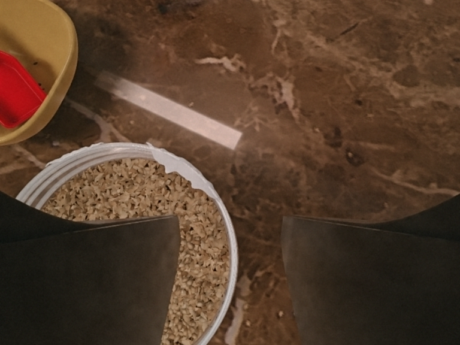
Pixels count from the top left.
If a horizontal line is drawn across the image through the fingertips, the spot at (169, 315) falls below it.
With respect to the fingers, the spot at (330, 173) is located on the right.
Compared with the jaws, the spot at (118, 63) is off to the left.
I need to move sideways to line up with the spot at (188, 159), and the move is 2.6 cm left.
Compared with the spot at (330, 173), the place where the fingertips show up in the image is lower.
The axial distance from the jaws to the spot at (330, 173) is 9.0 cm.
